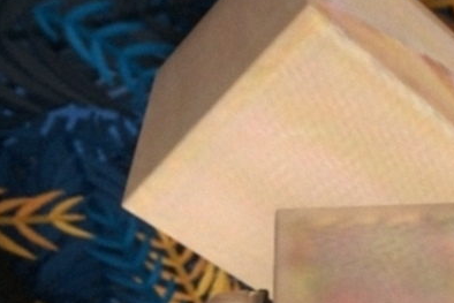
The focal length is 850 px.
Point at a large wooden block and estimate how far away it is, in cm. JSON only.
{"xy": [371, 75], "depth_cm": 15.9}
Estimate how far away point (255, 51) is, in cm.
16.0
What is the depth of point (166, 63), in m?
0.217
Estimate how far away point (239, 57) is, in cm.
16.7
